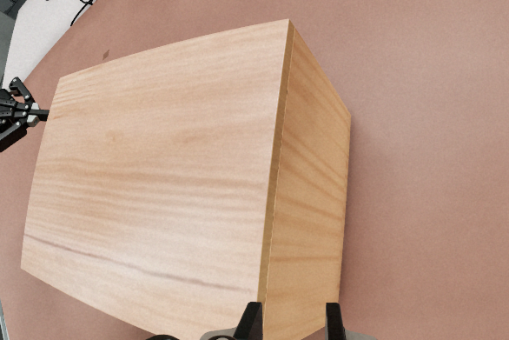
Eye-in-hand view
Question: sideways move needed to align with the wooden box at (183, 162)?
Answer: left: 9.3 cm

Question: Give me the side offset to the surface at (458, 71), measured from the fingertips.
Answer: right: 19.4 cm

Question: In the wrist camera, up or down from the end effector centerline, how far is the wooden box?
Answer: up: 7.1 cm

